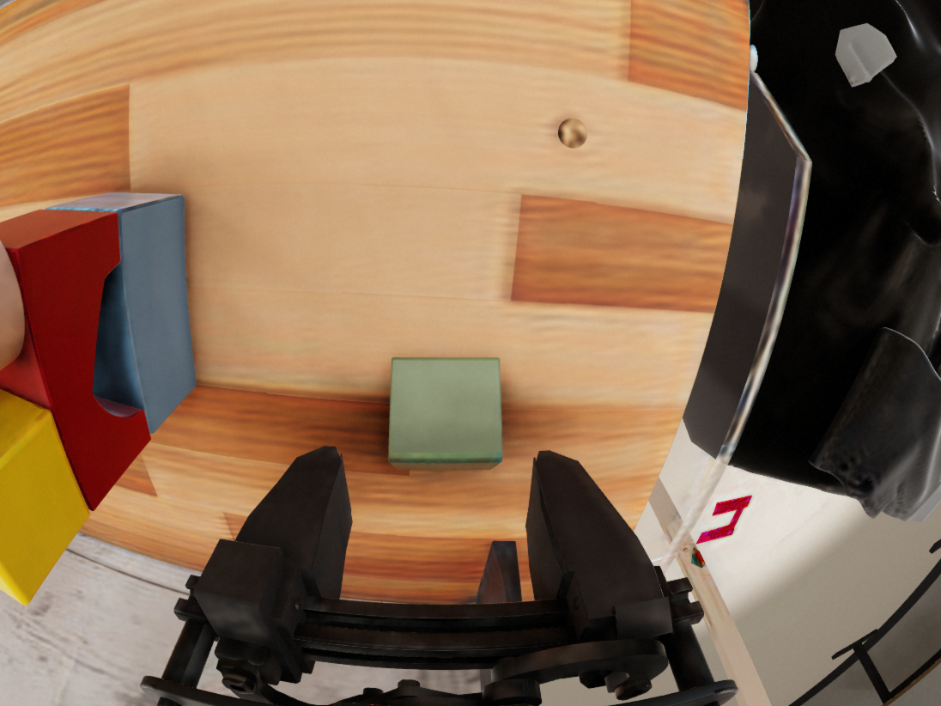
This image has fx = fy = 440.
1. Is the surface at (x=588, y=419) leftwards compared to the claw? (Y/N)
N
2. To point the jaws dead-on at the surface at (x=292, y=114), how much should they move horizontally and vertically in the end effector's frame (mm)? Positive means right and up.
(-36, 89)
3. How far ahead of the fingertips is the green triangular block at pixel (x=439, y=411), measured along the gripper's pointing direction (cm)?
1.4
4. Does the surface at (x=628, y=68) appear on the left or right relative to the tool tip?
right
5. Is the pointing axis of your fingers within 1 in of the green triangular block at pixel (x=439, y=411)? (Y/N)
Y
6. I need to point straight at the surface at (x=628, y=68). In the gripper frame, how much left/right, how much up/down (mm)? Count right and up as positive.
(47, 103)
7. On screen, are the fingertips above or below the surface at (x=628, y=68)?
below
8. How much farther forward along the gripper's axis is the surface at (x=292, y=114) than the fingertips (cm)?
2.4
